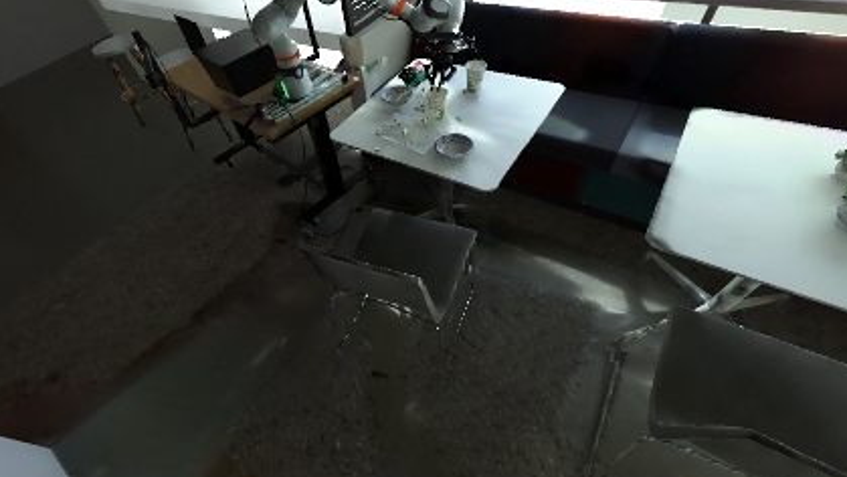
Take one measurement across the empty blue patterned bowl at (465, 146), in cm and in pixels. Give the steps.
Physical size ~ 14.9 cm
Opposite edges: (435, 146), (475, 146)
Apparent size = 475 - 435 = 40 px
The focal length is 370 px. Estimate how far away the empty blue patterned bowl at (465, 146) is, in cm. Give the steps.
Depth = focal length * physical size / apparent size = 370 * 14.9 / 40 = 137.8 cm
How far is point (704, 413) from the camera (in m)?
1.051
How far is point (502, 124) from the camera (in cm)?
149.8
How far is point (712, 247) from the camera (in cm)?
102.0
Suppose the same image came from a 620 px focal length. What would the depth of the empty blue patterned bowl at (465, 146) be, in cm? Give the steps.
Depth = focal length * physical size / apparent size = 620 * 14.9 / 40 = 230.9 cm
